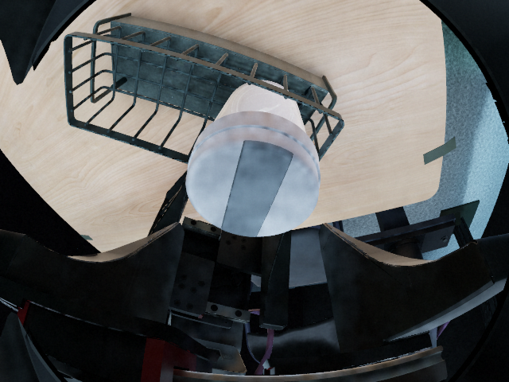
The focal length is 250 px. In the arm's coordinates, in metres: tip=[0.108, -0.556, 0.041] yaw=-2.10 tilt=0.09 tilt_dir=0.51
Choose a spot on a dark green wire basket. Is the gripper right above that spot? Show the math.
Dark green wire basket: at (157, 48)
Spot straight below the gripper: (251, 212)
Offset right in the picture ≈ -0.071 m
Offset up in the picture ≈ 0.085 m
Picture right, in the arm's axes = (cos(yaw), sin(yaw)) = (cos(-2.10), sin(-2.10)) = (-0.505, -0.863)
Picture up, in the arm's axes = (-sin(yaw), cos(yaw)) = (0.863, -0.505)
Move = offset right × picture right + offset up × picture up = -0.071 × (-0.505, -0.863) + 0.085 × (0.863, -0.505) = (0.109, 0.018) m
New position = tip + move = (0.108, -0.556) + (0.109, 0.018) = (0.217, -0.538) m
Distance to move = √(0.109² + 0.018²) = 0.110 m
Lined up (within 0.02 m)? 0.110 ≥ 0.02, so no
